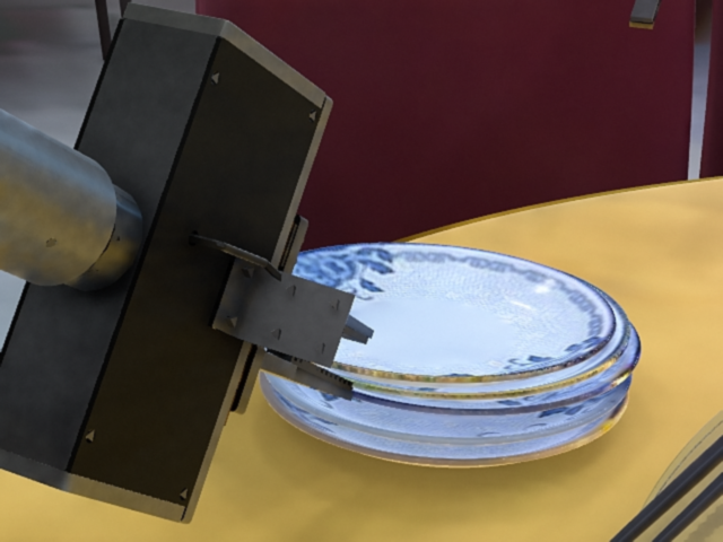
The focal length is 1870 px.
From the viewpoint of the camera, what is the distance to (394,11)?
1.511m

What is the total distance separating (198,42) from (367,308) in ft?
0.860

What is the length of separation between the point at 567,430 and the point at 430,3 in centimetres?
78.7

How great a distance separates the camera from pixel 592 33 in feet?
5.091

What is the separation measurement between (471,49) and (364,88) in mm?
95

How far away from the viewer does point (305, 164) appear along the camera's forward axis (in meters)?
0.665

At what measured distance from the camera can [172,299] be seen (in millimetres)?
614

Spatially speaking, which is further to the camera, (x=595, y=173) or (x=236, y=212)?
(x=595, y=173)

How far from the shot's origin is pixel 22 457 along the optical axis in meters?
0.597

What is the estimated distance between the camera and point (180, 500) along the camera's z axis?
64.4 centimetres

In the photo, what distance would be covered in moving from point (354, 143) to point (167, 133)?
0.925 metres

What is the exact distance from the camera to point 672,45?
157.0 centimetres

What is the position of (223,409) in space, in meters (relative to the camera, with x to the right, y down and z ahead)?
(-0.048, 0.048, 0.654)

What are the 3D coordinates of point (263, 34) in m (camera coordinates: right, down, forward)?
(-0.078, -0.189, 1.489)

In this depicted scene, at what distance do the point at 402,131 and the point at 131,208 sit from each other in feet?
3.110

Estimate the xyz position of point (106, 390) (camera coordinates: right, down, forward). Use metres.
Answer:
(-0.081, 0.038, 0.594)

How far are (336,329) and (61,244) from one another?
0.395ft

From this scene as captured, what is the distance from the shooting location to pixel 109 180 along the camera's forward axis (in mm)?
582

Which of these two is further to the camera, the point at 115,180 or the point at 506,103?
the point at 506,103

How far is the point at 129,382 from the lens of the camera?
0.604m

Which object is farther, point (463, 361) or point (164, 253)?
point (463, 361)

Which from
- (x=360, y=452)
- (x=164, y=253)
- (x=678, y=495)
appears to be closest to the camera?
(x=164, y=253)

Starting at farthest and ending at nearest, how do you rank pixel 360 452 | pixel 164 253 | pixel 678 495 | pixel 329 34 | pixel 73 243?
1. pixel 329 34
2. pixel 360 452
3. pixel 678 495
4. pixel 164 253
5. pixel 73 243
